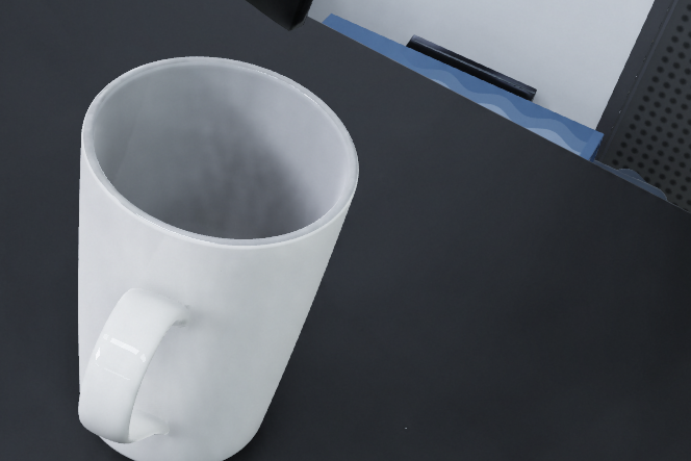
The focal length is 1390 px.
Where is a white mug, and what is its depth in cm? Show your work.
Pixel: (231, 150)
Edges: (78, 259), (326, 267)
Size in the image = sqrt((326 - 78)^2 + (267 - 259)^2) = 248 px
Real size ≈ 7.8 cm
Depth = focal length * real size / size in the image = 1390 * 7.8 / 248 = 43.7 cm
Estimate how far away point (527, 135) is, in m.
0.671
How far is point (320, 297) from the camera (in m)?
0.569
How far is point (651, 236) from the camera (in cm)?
64.4
